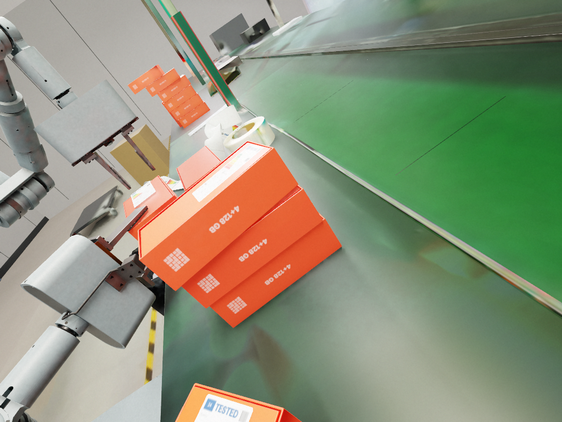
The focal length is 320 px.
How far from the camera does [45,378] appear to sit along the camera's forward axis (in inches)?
14.53

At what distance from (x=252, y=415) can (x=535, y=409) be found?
0.194 m

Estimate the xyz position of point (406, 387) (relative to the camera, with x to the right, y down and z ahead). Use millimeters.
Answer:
(106, 148, 267)

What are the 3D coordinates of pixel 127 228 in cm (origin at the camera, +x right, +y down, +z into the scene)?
(-23.7, 2.7, 48.7)

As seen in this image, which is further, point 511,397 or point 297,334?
point 297,334

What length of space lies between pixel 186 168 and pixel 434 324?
57.6cm

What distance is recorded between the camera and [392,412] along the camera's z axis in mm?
259

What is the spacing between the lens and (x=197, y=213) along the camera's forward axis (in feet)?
1.086

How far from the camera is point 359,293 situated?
36.2 cm

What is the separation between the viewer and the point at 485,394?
237 mm

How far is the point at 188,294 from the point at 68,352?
7.16 inches

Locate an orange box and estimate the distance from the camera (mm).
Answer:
(189,409), 227 mm

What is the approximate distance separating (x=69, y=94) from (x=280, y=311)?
1.797 ft

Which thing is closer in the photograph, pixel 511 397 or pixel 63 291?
pixel 511 397

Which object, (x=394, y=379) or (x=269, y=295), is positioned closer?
(x=394, y=379)

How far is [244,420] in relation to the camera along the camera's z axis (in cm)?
19.4

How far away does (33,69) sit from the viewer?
54.6 centimetres

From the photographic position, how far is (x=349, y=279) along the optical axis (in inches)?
15.12
